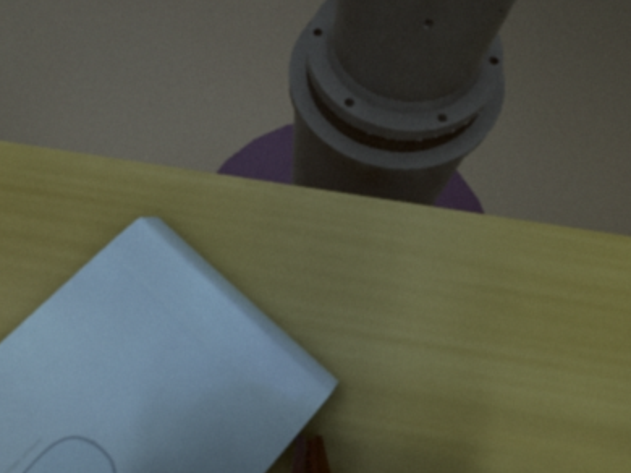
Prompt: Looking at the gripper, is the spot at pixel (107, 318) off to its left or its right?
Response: left

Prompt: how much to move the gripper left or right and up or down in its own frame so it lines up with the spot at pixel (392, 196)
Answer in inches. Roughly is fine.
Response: right by 3 inches and up by 6 inches

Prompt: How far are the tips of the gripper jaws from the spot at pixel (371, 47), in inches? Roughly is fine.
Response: 9 inches

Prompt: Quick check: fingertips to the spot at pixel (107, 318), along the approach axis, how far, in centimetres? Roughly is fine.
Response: 1 centimetre

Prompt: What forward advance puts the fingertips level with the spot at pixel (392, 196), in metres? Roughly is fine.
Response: 0.12 metres

